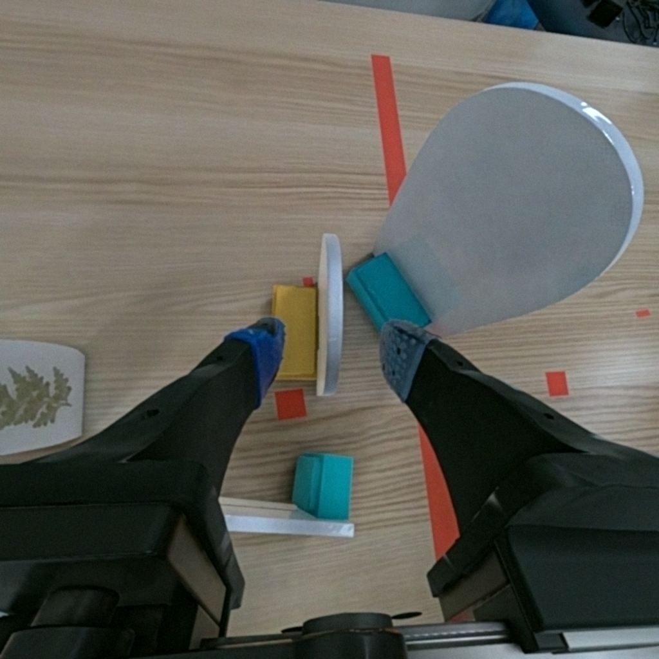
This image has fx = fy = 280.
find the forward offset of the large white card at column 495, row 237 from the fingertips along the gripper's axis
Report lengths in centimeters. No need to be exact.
Approximately 2 cm

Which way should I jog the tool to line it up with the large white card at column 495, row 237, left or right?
Right

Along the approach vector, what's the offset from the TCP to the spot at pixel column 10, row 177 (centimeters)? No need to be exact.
Approximately 14 cm

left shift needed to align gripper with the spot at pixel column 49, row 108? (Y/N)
Y

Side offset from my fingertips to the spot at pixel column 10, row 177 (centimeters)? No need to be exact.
22 cm left

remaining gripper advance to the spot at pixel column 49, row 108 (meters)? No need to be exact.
Approximately 0.19 m

